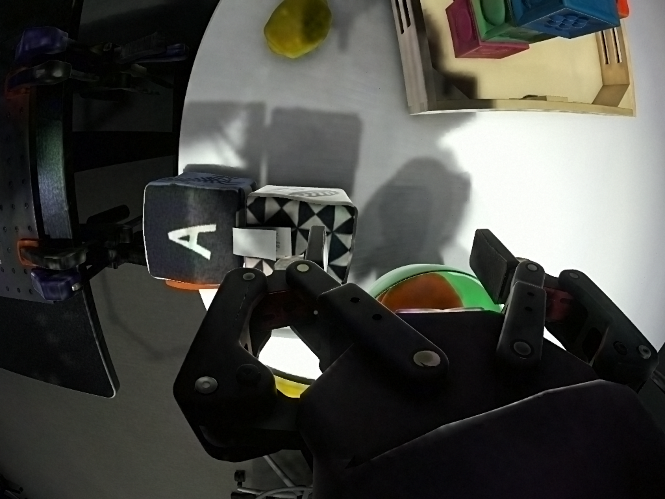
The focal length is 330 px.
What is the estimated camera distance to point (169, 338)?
1178mm

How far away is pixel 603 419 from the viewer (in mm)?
30

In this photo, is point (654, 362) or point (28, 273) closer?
point (654, 362)

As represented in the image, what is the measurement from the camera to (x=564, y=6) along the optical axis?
11.5 centimetres

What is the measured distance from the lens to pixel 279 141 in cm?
28.9

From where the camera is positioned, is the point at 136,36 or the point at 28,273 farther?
the point at 136,36

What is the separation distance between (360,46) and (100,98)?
0.351 m

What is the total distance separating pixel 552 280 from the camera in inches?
4.51

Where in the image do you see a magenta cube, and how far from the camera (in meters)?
(462, 25), 0.232 meters

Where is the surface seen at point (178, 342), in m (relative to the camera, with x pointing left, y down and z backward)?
(0.612, 0.369, -1.184)

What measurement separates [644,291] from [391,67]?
0.562 meters

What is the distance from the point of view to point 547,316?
0.114 metres

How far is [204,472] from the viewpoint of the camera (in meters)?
1.484

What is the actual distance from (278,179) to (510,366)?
10.51 inches

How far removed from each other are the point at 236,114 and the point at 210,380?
0.268 m

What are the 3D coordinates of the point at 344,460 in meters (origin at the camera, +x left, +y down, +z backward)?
(-0.002, 0.039, -0.052)

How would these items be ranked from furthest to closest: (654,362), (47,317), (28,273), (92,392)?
(92,392) > (47,317) > (28,273) > (654,362)

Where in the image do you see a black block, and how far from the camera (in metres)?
[178,226], 0.224 metres

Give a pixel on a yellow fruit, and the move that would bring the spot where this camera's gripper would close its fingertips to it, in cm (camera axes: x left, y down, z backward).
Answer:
(312, 19), offset (5.0, -16.9, -4.3)

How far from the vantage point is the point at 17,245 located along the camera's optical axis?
0.244 metres
